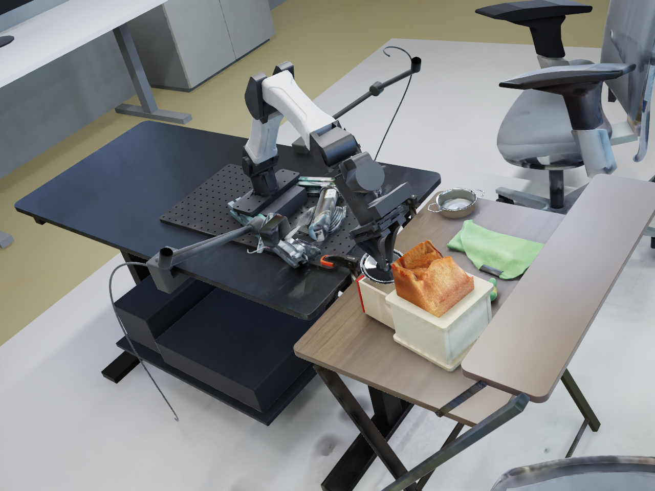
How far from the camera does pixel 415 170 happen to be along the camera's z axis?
190.5cm

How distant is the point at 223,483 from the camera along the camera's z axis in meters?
2.093

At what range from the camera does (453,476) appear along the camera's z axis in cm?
195.1

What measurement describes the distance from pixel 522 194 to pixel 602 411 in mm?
980

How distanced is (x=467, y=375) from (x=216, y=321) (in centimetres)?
127.8

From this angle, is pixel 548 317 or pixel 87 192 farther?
pixel 87 192

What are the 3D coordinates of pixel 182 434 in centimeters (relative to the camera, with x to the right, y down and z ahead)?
(-46.7, 61.2, 227.9)

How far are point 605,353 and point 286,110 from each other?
1364mm

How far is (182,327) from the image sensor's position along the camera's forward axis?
2.292 meters

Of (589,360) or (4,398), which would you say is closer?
(589,360)

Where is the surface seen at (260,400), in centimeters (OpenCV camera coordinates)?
(-19.3, 44.6, 202.5)

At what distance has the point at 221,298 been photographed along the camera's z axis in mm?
2375

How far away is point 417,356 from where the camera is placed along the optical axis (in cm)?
136.2

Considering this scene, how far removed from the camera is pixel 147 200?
2069 millimetres

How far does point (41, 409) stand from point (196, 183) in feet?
3.547

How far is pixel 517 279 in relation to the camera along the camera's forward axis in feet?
4.864

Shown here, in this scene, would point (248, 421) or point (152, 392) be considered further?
point (152, 392)
